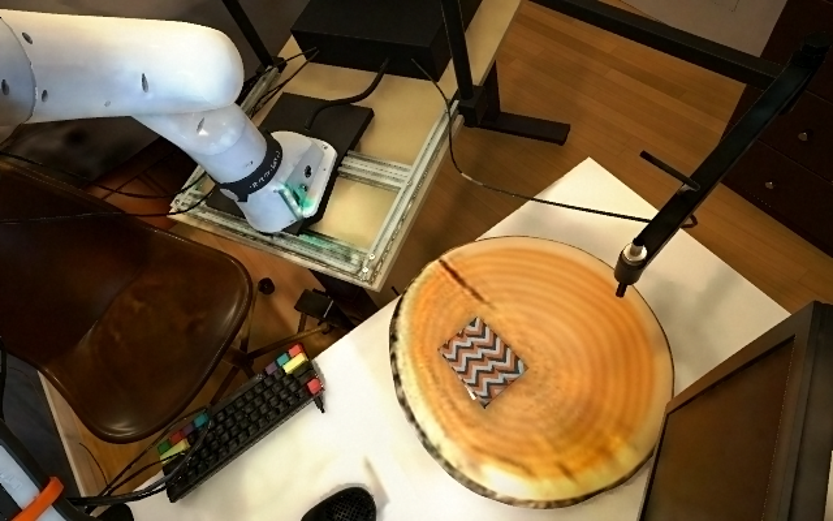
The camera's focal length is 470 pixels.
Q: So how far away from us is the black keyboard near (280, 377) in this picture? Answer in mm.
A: 779 millimetres
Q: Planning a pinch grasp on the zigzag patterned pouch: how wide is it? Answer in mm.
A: 97 millimetres
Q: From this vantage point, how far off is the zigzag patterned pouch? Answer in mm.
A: 640 millimetres
